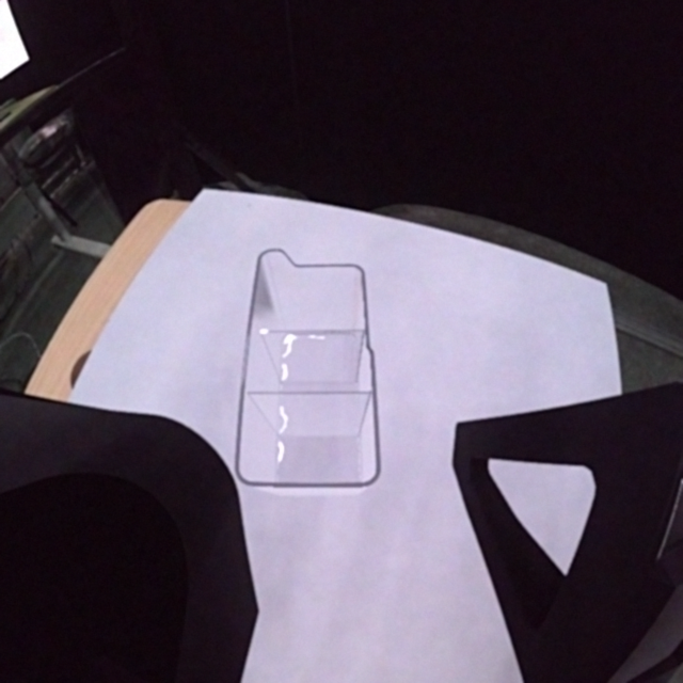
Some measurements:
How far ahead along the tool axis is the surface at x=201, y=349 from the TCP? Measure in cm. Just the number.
17.6
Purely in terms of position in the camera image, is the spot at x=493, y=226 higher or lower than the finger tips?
higher
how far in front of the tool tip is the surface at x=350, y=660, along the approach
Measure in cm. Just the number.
4.6
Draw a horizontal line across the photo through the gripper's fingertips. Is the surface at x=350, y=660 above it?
no
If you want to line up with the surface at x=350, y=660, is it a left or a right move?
right
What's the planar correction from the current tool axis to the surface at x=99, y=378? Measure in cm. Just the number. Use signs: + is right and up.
-20.5, -1.9
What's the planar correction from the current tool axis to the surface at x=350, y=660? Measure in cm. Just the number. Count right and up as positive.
1.7, -18.9
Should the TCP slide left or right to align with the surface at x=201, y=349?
left
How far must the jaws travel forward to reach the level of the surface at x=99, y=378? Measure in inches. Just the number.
6.2
